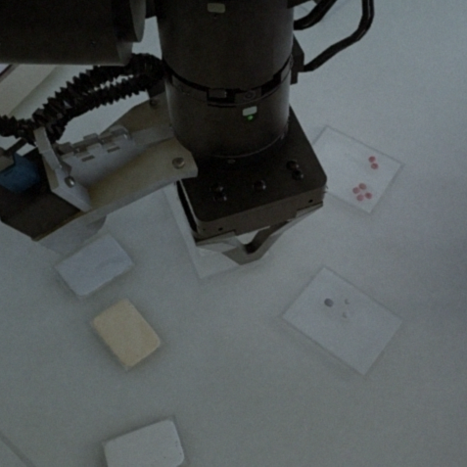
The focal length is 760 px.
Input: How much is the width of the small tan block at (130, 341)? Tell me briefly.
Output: Best guess: 2.7 centimetres.
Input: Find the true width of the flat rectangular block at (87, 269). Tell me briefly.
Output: roughly 4.0 centimetres
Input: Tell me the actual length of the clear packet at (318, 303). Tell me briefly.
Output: 6.2 centimetres or so.
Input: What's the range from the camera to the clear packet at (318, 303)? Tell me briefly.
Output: The clear packet at (318, 303) sits about 44.1 centimetres away.
